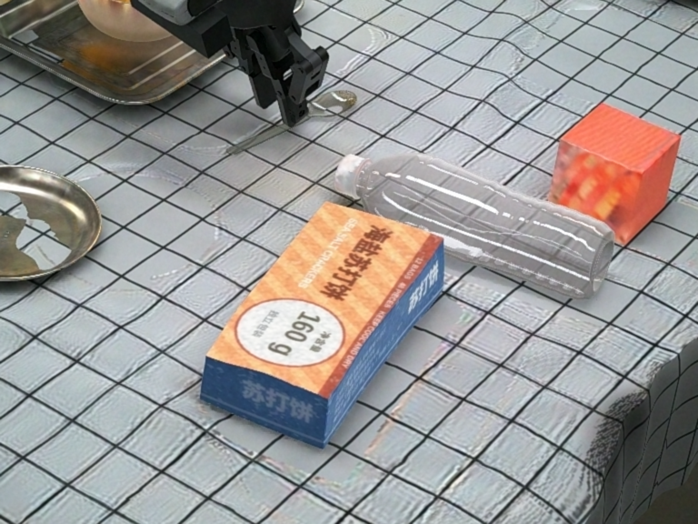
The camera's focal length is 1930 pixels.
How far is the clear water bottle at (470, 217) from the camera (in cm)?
144.9
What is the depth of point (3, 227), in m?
1.429
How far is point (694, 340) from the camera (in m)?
1.400
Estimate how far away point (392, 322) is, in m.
1.332
